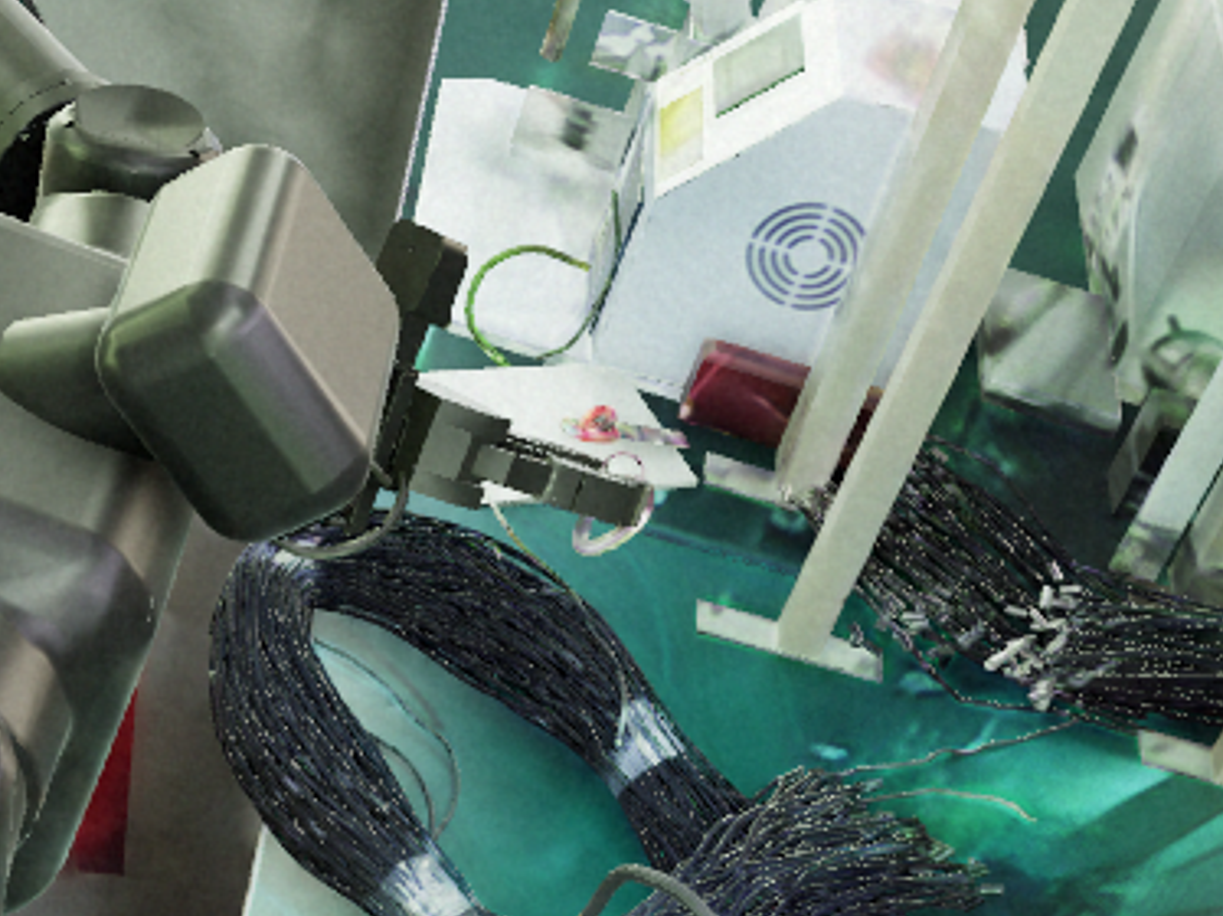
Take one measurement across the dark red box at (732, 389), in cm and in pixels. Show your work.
Actual span ≈ 8.5 cm
Endpoints: (687, 376), (794, 408)
Apparent span = √((794 - 687)² + (408 - 376)²) = 112 px
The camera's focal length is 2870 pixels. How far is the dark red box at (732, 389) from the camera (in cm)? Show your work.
Depth = focal length · actual span / apparent span = 2870 · 8.5 / 112 = 217.8 cm
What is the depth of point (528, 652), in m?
1.841
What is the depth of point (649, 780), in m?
1.795
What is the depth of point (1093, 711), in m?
2.044
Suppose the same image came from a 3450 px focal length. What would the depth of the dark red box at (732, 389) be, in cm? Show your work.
Depth = focal length · actual span / apparent span = 3450 · 8.5 / 112 = 261.8 cm
